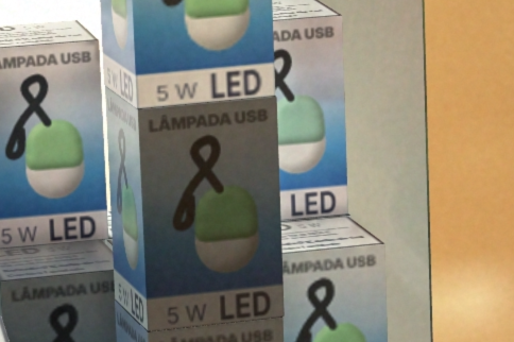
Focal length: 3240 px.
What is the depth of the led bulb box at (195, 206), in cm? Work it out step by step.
Real span ≈ 9.4 cm
Edges: (191, 104), (200, 326)
Span in the image = √((200 − 191)² + (326 − 104)²) = 222 px
Distance = focal length × real span / span in the image = 3240 × 9.4 / 222 = 137.2 cm
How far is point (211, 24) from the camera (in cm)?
132.9
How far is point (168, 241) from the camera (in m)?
1.345
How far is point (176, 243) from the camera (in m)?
1.346
